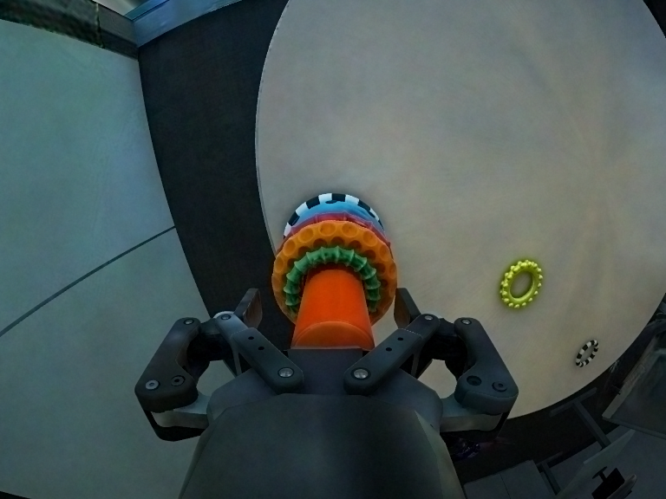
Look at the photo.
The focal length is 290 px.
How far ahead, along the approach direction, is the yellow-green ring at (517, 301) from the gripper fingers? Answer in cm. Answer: 11.6 cm
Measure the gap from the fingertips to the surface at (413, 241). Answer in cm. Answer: 15.5 cm
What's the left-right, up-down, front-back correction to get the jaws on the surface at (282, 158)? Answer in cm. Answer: 4.9 cm to the left, 9.3 cm up and 12.3 cm forward
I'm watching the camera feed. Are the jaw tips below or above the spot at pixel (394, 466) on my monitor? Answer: above
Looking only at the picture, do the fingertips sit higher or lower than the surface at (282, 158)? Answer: lower
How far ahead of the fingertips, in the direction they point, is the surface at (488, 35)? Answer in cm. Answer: 11.6 cm
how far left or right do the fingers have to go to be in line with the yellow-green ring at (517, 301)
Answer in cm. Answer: 24.7 cm to the right
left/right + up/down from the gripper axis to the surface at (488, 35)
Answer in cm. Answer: 18.2 cm to the right and 25.5 cm up
